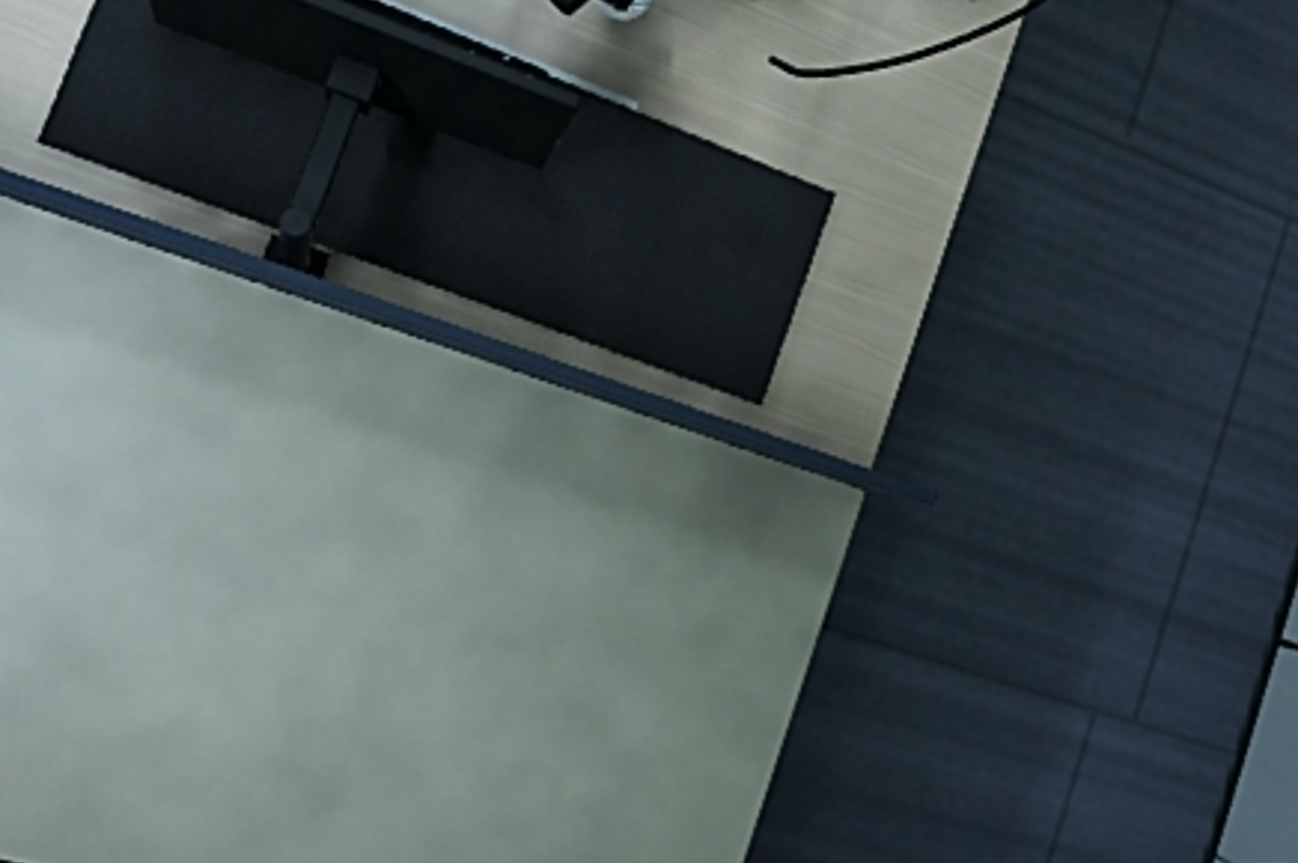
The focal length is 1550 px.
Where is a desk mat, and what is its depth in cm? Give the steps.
Pixel: (704, 278)
Endpoints: (535, 324), (616, 104)
Apparent size = √((616 - 535)² + (324 - 104)²) = 234 px
True size ≈ 31.5 cm
Depth = focal length · true size / apparent size = 1550 · 31.5 / 234 = 208.7 cm
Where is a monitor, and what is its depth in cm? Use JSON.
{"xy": [317, 22], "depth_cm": 173.9}
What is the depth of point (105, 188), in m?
1.908
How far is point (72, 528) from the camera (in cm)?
189.9
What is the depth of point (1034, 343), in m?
3.089
